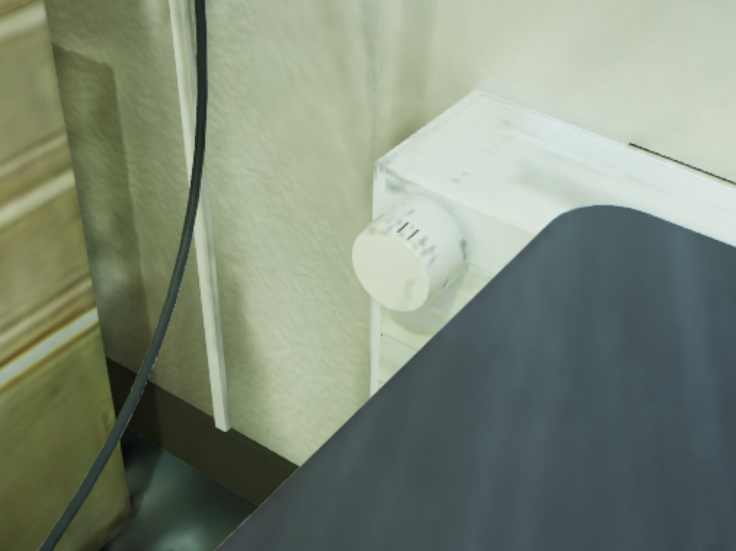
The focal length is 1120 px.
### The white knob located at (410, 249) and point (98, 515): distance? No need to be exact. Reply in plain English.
Straight-line distance, the white knob located at (410, 249) to point (98, 515): 0.68 metres.

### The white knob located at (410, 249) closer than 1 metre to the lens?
Yes.

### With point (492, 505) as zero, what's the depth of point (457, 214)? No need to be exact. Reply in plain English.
With point (492, 505) set to zero depth, point (457, 214) sits at 0.36 metres.

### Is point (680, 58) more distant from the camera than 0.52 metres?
Yes.

